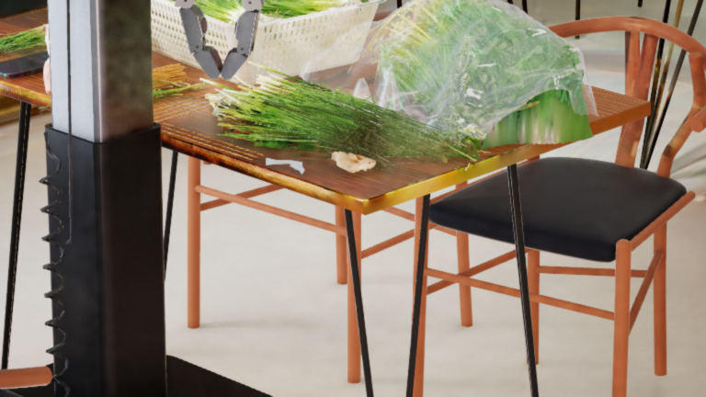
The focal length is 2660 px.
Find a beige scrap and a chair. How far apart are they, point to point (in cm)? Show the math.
Beige scrap: pixel (351, 164), depth: about 417.0 cm
Chair: pixel (581, 201), depth: about 493.2 cm
Gap across the image: about 43.0 cm
Depth gap = 493.2 - 417.0 = 76.2 cm
Distance = sqrt(gap across the image^2 + depth gap^2) = sqrt(43.0^2 + 76.2^2) = 87.5 cm
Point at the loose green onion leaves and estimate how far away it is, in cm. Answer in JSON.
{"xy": [182, 88], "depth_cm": 457.4}
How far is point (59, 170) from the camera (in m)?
4.229
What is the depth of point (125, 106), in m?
4.238
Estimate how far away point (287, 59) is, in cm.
463.2
